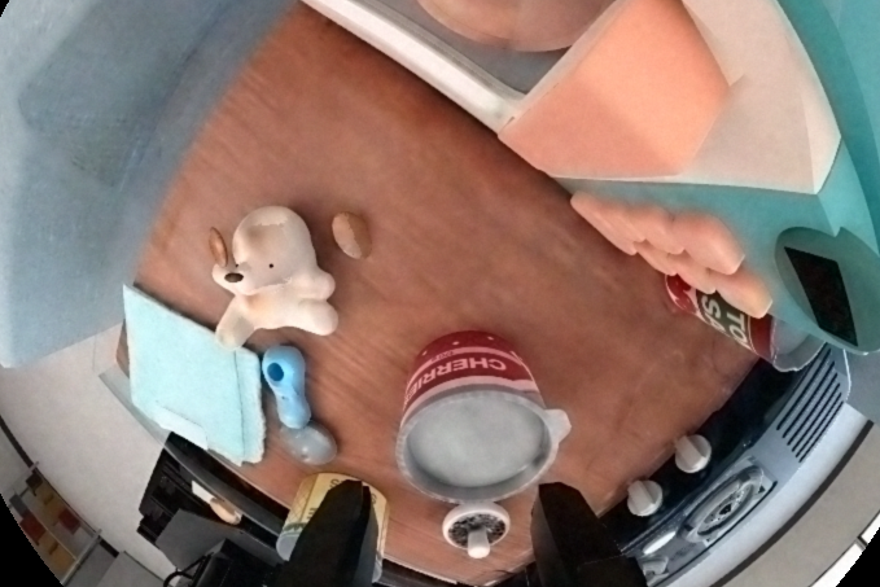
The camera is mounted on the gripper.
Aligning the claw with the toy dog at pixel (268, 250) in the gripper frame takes 75 millimetres left and 73 millimetres up.
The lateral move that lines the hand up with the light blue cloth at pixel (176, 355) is 170 millimetres left.
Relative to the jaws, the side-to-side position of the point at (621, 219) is 55 millimetres right.
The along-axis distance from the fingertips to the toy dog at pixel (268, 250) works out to 50 millimetres.
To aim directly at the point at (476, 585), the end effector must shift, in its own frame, down.
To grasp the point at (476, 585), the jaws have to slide right.
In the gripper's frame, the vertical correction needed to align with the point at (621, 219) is 87 millimetres up.
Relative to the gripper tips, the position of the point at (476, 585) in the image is lower.
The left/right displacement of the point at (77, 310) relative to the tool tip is 367 millimetres left.
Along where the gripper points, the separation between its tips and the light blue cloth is 72 millimetres.
